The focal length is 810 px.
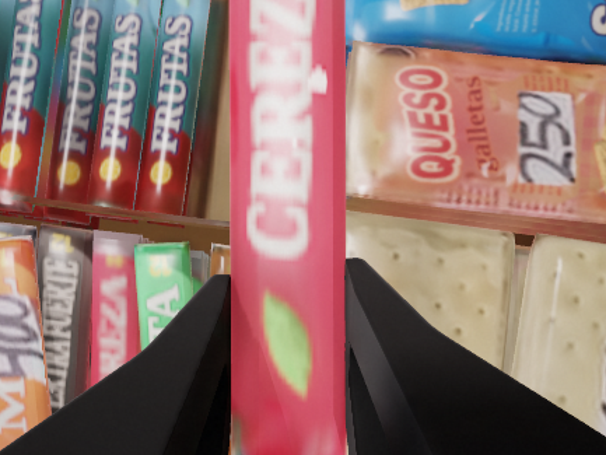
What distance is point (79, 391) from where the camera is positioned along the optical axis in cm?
27.0

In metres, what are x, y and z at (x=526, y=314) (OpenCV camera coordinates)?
(0.076, 0.030, 0.276)

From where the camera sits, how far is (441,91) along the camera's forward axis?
0.28 m

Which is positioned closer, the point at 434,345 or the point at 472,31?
the point at 434,345

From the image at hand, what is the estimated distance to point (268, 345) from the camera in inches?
4.80

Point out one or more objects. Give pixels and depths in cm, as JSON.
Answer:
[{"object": "candy stick pack", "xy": [293, 261], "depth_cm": 12.3}, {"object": "salmon orange cracker pack", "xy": [498, 157], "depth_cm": 27.3}, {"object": "fruit candy roll", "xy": [79, 128], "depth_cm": 29.4}]

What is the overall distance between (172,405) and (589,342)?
8.40 inches

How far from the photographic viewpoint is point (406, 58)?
0.918ft

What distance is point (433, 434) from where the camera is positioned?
2.68 inches

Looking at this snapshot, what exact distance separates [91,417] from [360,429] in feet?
0.16

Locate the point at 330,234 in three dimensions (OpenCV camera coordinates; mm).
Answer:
(4, 1, 123)

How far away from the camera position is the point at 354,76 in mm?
283

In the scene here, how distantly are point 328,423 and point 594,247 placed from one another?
177 millimetres

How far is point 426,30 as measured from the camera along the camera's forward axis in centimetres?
29.0

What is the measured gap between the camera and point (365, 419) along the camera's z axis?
114 mm

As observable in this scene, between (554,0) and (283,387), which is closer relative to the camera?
(283,387)

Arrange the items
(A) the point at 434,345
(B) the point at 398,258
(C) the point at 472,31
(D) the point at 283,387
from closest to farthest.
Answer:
(A) the point at 434,345, (D) the point at 283,387, (B) the point at 398,258, (C) the point at 472,31

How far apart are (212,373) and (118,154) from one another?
202mm
